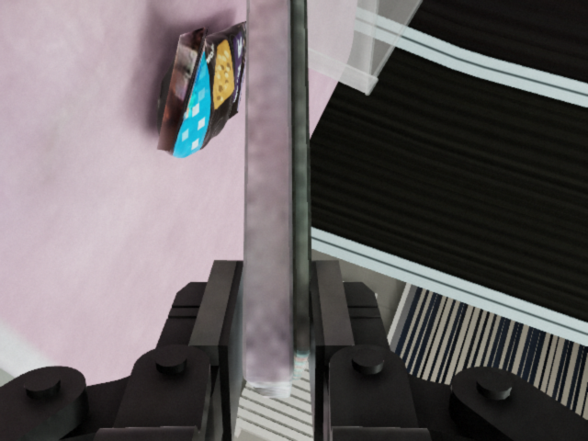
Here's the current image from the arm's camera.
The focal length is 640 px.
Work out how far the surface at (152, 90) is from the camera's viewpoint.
approx. 47.8 cm
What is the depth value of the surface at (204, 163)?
approx. 62.1 cm
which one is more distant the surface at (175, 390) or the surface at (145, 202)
the surface at (145, 202)
